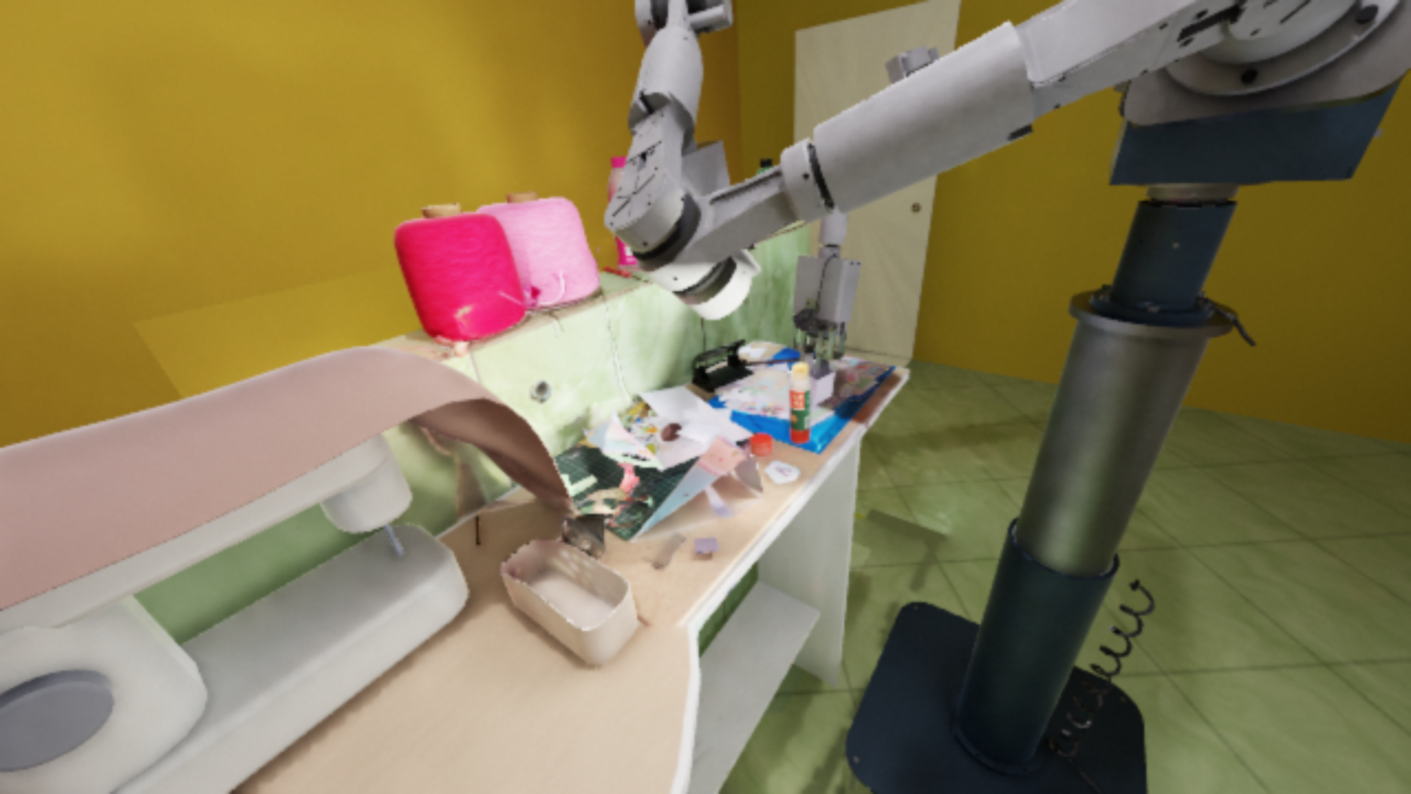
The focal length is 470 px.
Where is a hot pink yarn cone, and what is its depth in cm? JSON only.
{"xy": [479, 294], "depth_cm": 57.7}
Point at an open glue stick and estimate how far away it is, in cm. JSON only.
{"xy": [801, 417], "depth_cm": 69.5}
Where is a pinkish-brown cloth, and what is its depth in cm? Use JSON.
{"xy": [243, 444], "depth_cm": 29.8}
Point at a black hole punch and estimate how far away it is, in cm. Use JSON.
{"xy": [713, 378], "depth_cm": 92.1}
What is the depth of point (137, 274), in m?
1.341
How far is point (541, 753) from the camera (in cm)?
37.2
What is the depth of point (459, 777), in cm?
36.1
